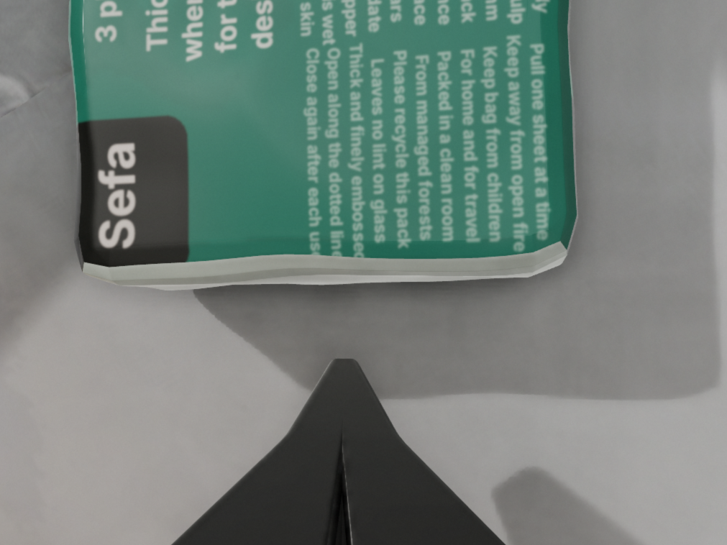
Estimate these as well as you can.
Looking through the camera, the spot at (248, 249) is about 0.115 meters away.
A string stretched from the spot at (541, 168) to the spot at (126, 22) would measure 0.083 meters.
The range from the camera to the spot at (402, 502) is 0.065 meters.
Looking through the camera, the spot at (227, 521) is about 0.061 meters away.
